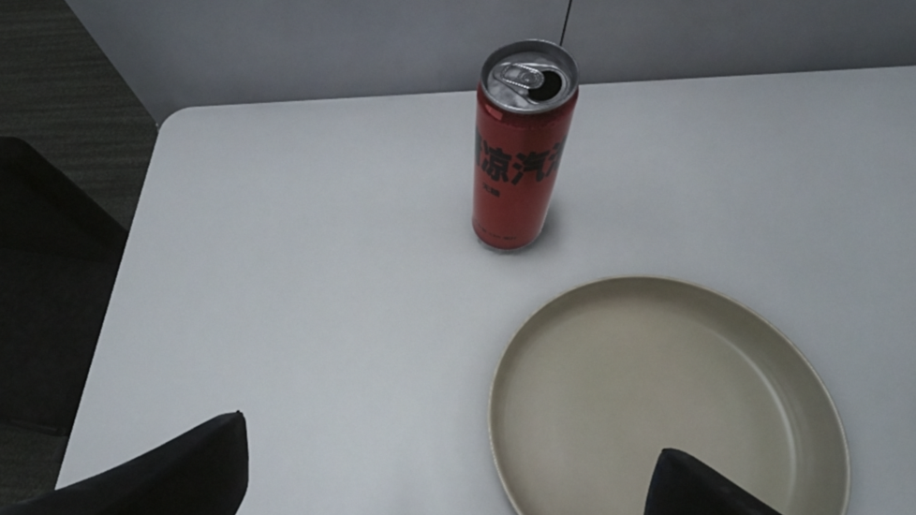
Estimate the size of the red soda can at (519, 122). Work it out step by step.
True size: about 14.4 cm
Edge pixels: (487, 245), (541, 40)
Apparent size = sqrt((541 - 487)^2 + (245 - 40)^2) = 212 px
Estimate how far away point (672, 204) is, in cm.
39.8
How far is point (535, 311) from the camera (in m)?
0.340
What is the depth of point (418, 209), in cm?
42.4
